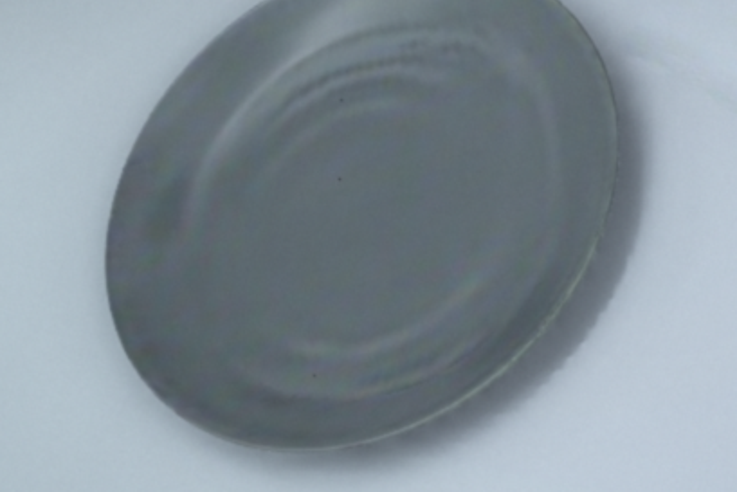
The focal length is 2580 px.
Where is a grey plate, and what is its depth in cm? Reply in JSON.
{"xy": [451, 229], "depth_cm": 84.7}
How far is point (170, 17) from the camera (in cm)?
94.2
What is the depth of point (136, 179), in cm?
88.4
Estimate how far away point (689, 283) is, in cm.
81.2
